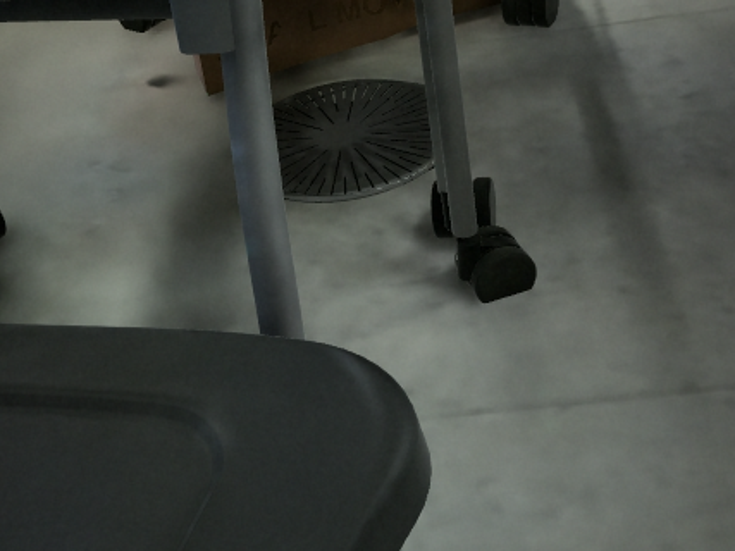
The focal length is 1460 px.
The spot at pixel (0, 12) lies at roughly 63.6 cm from the camera.
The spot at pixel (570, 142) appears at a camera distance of 129.6 cm.
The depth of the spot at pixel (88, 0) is 62.3 cm.
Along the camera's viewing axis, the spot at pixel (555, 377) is 101.8 cm out.
